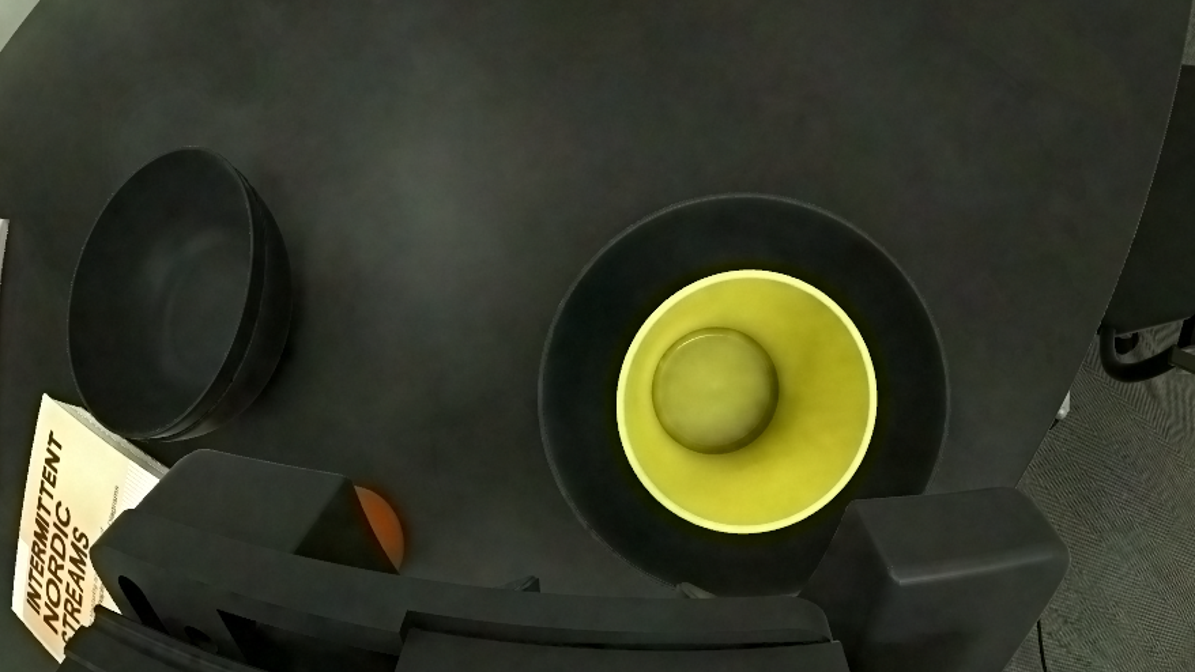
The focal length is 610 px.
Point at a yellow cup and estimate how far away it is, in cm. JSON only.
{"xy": [716, 421], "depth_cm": 24.7}
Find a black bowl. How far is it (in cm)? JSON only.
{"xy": [159, 302], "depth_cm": 32.0}
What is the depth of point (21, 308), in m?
0.362
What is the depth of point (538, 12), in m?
0.388
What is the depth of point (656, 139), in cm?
34.7
